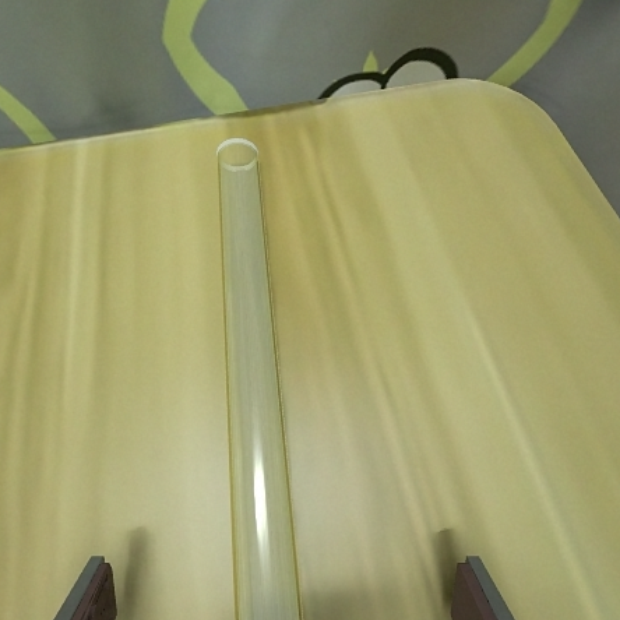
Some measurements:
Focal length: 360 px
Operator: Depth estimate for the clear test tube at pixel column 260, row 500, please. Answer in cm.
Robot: ~11.2 centimeters
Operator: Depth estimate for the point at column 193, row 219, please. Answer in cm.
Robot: ~16.5 centimeters
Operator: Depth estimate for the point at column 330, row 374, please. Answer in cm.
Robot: ~14.5 centimeters
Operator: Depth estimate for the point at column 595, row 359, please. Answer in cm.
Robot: ~15.2 centimeters
